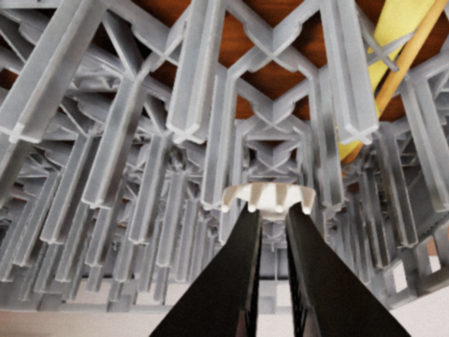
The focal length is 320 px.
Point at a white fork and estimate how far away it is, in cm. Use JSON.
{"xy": [271, 203], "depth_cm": 11.4}
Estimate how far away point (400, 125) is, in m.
0.220
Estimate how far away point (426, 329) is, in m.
0.481
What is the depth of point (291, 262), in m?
0.122
